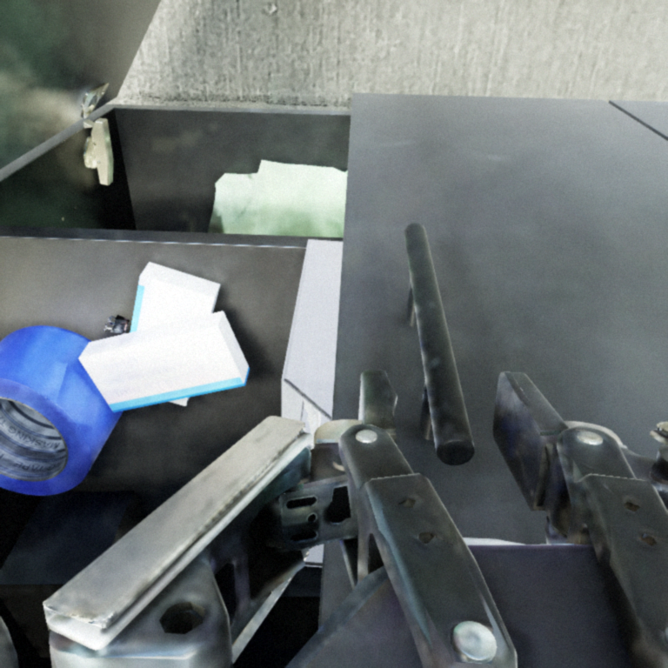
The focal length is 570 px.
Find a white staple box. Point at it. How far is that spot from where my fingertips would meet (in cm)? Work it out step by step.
Where the fingertips would meet: at (440, 400), depth ≈ 16.9 cm
White staple box: at (127, 380), depth ≈ 42.7 cm
Forward = object depth − fingertip depth = 42.7 − 16.9 = 25.8 cm
Right of the fingertips ≈ -18.6 cm
Down from the fingertips ≈ 1.5 cm
Straight-line distance = √(forward² + right² + down²) = √(25.8² + (-18.6)² + 1.5²) = 31.8 cm
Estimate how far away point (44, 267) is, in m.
0.42
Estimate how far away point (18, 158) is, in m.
0.54
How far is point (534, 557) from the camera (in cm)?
9.1
